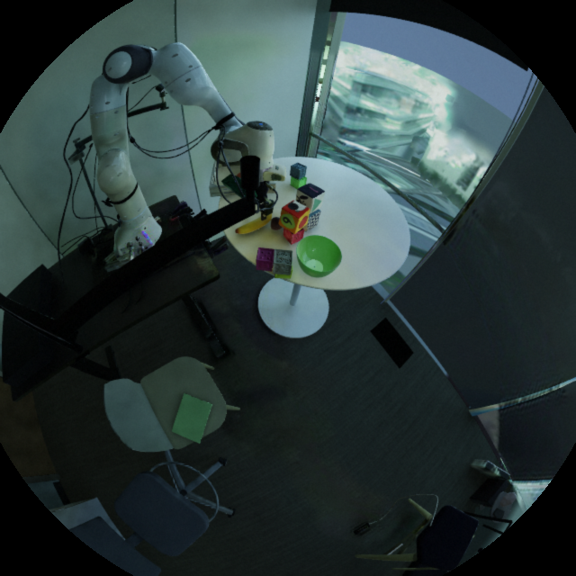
Question: Which is nearer to the camera, would you say: the green bowl at (324,260) or the green rectangular slab at (187,416)?
Answer: The green bowl is closer to the camera.

Question: How far is the multicolored toy cube at (293,213) from where the picture was taken, in millimetres?
Answer: 717 mm, roughly.

Question: what depth is the patterned cube at (306,192) at
[millimetres]
Answer: 750 mm from the camera.

Question: How far is the swivel chair at (170,508) away from the patterned cube at (306,192), in millimetres?
Answer: Just about 1512 mm.

Question: Report the point-to-point distance between the green rectangular slab at (187,416) and the green bowl at (324,260). [millimetres]
Answer: Approximately 1051 mm.

